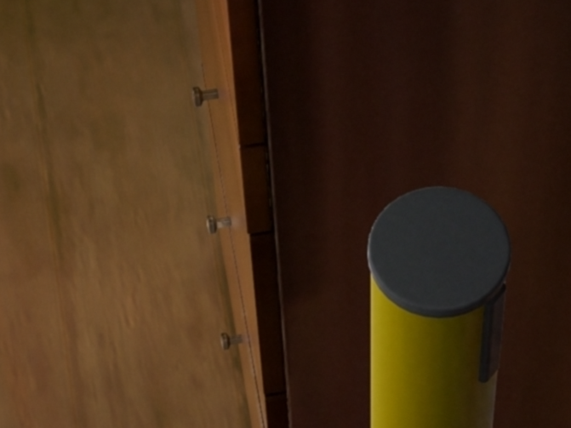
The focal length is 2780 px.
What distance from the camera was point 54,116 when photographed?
2.521 metres

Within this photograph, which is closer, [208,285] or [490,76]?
[490,76]

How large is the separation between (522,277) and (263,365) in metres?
0.192

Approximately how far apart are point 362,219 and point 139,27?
2.925 feet

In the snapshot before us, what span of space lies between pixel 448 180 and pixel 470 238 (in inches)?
15.36

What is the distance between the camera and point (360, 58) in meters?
1.550

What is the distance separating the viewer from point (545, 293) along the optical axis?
1.836 m

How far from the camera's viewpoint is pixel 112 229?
96.88 inches

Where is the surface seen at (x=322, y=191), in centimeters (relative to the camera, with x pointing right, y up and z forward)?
(2.3, 1.4, 167.2)

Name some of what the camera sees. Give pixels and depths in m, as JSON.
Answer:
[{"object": "barrier post", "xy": [445, 385], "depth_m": 1.350}]

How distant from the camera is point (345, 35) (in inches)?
60.15

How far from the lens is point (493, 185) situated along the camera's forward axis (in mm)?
1699

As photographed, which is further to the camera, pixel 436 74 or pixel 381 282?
pixel 436 74

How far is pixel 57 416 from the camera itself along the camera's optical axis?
7.782 ft

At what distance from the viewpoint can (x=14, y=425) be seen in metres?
2.369

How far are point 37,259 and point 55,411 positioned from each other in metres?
0.150

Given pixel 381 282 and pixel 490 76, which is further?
pixel 490 76

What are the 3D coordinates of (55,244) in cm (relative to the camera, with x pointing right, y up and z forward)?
(-20.2, -2.7, 245.5)
